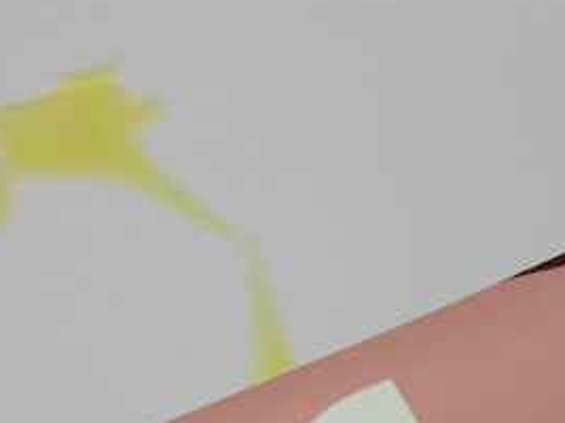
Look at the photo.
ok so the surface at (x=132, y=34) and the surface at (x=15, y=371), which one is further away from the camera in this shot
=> The surface at (x=132, y=34).
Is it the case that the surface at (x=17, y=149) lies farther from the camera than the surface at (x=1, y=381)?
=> Yes.
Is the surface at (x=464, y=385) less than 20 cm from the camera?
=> Yes.
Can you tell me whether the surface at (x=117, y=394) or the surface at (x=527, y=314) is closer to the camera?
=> The surface at (x=117, y=394).
